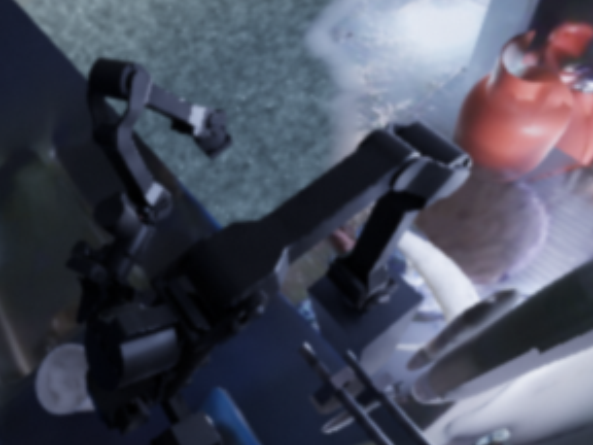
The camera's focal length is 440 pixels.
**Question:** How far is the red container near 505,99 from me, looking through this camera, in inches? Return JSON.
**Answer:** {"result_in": 57.1}

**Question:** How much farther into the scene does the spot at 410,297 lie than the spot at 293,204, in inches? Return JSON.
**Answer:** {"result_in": 16.6}

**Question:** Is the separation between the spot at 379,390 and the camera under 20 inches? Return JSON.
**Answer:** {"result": true}

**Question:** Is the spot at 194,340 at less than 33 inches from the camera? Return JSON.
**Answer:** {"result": true}

